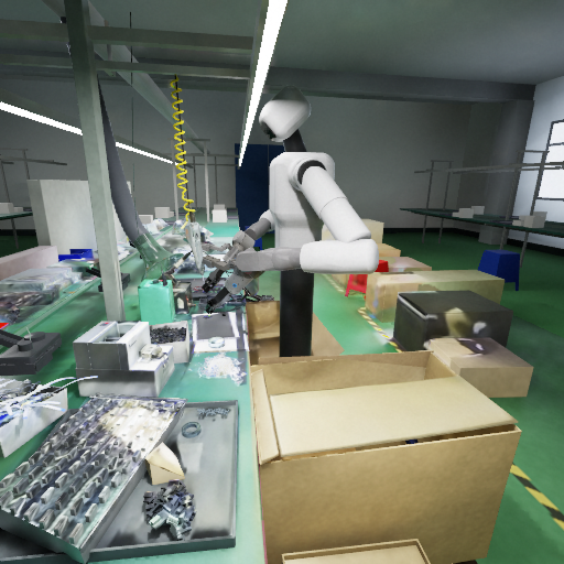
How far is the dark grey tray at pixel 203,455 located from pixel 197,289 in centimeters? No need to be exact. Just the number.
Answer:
107
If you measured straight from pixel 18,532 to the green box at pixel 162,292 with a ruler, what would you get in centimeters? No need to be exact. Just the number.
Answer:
79
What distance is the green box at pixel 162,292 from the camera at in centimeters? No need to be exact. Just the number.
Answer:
120
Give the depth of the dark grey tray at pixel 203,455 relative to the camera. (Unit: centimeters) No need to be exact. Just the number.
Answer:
64
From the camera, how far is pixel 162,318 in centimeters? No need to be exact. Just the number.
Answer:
123
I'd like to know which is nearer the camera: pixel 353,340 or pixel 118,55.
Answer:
pixel 118,55
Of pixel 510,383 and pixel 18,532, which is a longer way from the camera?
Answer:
pixel 510,383
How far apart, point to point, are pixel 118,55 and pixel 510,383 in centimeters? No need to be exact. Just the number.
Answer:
273
